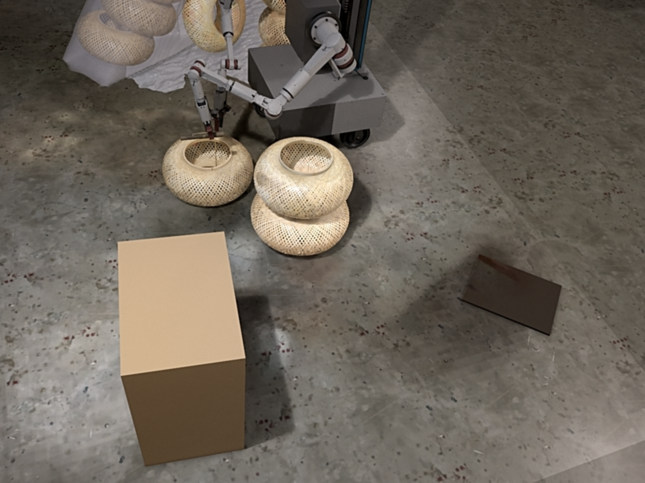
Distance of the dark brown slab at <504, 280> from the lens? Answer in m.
It's roughly 2.92 metres from the lens.
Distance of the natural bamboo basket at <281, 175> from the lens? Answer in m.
It's roughly 2.64 metres from the lens.
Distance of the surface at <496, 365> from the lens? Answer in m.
It's roughly 2.62 metres from the lens.
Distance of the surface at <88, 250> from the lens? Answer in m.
It's roughly 2.81 metres from the lens.
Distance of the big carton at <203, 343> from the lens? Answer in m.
It's roughly 1.83 metres from the lens.
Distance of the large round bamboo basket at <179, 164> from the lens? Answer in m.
It's roughly 2.99 metres from the lens.
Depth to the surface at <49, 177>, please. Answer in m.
I'd say 3.09 metres.
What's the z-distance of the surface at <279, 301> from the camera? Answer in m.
Depth: 2.73 metres.
